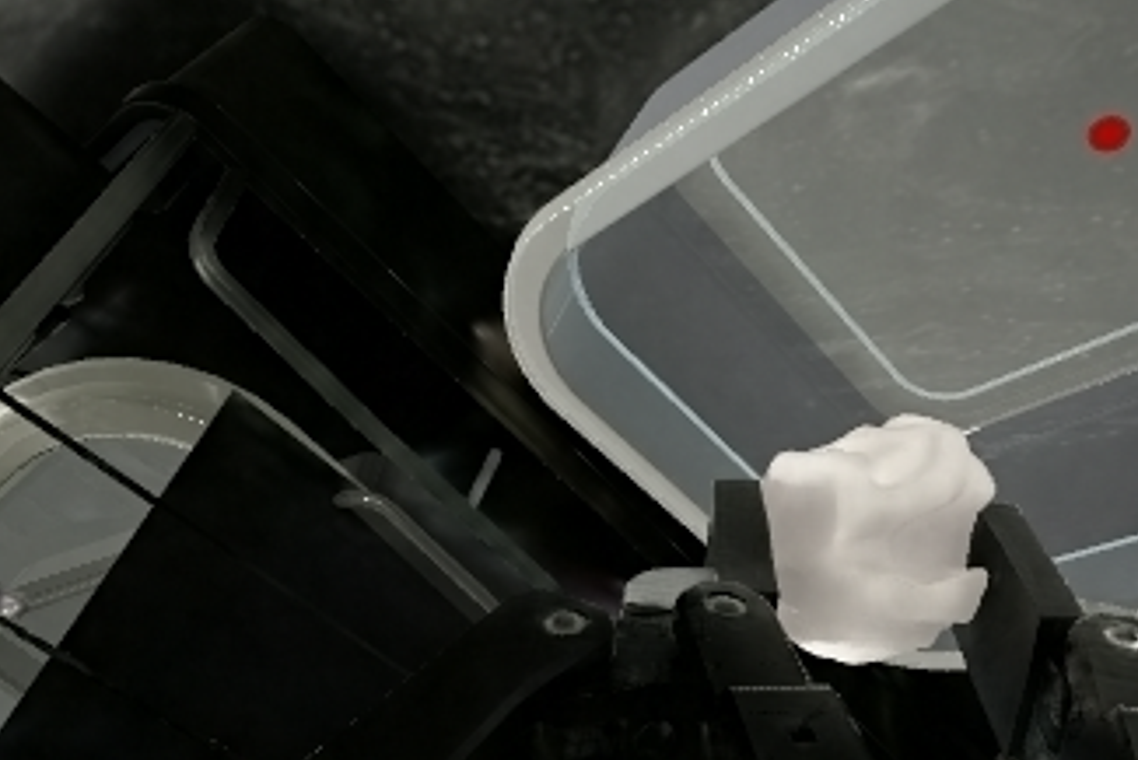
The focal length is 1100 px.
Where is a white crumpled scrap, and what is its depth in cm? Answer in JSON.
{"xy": [838, 541], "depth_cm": 15.3}
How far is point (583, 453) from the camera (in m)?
0.259
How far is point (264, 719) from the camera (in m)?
0.195
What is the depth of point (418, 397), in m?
0.290
